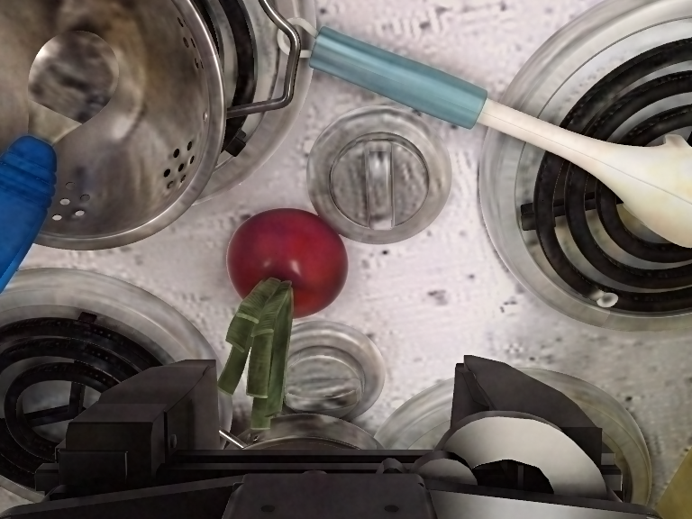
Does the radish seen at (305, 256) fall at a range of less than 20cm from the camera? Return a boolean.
false
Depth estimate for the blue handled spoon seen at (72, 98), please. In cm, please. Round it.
21cm
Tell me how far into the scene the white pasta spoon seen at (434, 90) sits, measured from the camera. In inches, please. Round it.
9in
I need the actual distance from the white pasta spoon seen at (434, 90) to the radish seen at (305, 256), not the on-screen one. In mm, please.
78mm
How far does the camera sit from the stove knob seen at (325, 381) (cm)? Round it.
29cm
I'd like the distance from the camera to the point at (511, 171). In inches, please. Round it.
10in
